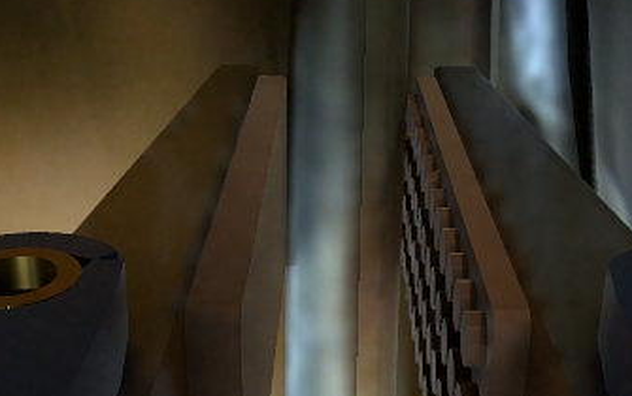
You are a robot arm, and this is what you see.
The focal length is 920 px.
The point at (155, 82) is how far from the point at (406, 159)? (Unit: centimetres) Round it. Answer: around 6 cm
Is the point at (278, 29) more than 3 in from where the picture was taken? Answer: yes
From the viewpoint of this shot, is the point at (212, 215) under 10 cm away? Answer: yes
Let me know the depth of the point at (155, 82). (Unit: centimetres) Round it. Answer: around 14 cm
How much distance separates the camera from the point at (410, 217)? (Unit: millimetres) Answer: around 91 mm
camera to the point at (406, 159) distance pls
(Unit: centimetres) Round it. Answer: around 9 cm
